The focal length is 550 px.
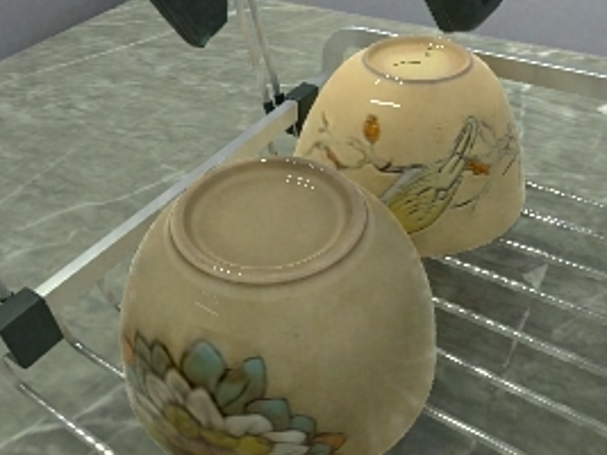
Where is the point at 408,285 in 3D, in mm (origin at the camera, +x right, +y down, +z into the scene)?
(30, 17, 163)

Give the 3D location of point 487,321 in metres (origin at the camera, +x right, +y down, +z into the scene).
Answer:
(0.069, 0.036, 0.210)

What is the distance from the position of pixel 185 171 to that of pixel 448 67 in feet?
0.642

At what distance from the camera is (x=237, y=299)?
0.143 m

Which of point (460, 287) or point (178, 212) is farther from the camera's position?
point (460, 287)

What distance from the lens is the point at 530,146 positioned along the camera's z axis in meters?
0.384

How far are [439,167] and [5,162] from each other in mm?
313

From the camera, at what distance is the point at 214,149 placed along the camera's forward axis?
38.9 centimetres

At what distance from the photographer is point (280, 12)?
1.925 feet

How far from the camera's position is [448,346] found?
0.257m

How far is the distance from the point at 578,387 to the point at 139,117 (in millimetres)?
346

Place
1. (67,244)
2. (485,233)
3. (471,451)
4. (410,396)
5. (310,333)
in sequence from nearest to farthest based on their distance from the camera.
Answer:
(310,333) < (410,396) < (471,451) < (485,233) < (67,244)

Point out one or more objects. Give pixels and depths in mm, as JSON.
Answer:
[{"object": "beige bowl", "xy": [230, 296], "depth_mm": 144}]

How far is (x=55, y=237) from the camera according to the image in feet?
1.045

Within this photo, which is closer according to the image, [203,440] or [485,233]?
[203,440]

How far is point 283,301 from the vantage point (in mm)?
143

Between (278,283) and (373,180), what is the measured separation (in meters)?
0.097

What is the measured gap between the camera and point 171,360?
0.149 m
